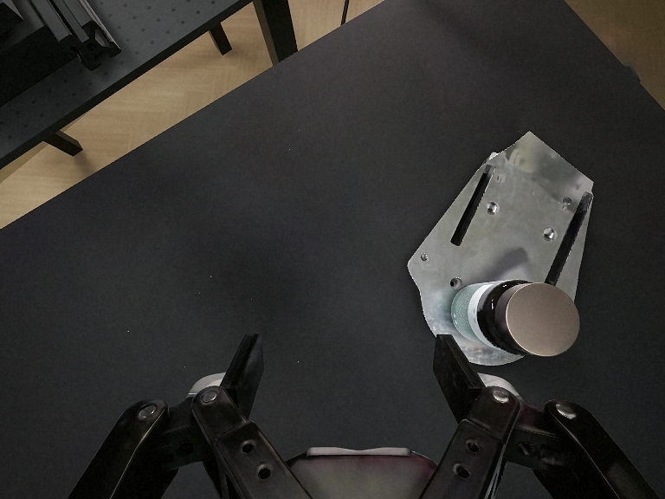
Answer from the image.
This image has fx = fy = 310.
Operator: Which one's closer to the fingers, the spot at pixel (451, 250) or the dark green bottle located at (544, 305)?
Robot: the dark green bottle located at (544, 305)
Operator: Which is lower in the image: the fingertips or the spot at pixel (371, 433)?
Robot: the spot at pixel (371, 433)
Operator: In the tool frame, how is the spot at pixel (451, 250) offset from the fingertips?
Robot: 130mm to the right, 20mm down, 201mm forward
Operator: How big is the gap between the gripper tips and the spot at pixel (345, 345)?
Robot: 219mm
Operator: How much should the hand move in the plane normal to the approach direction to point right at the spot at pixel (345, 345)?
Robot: 7mm to the right, 130mm down
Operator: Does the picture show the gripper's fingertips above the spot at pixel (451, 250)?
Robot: no
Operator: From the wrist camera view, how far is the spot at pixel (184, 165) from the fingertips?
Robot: 363mm
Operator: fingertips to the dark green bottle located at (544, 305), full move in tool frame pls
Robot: 152mm to the right, 19mm down, 68mm forward
